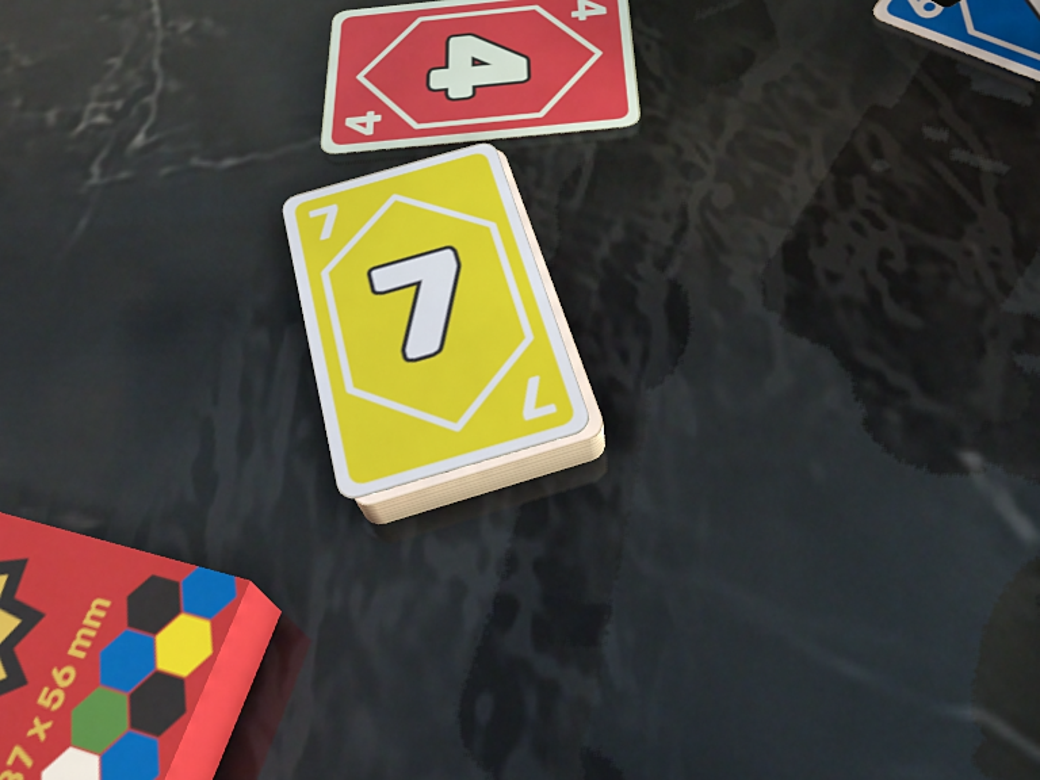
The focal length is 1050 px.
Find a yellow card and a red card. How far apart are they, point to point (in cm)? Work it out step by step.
Yellow card: at (467, 298), depth ≈ 24.3 cm
Red card: at (435, 87), depth ≈ 29.1 cm
Difference in the image plane ≈ 6.4 cm
Depth difference = 29.1 − 24.3 = 4.8 cm
Total distance = √(difference in the image plane² + depth difference²) = √(6.4² + 4.8²) = 8.0 cm
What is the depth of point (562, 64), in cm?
29.0
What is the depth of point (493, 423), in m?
0.226
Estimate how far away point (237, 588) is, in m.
0.204
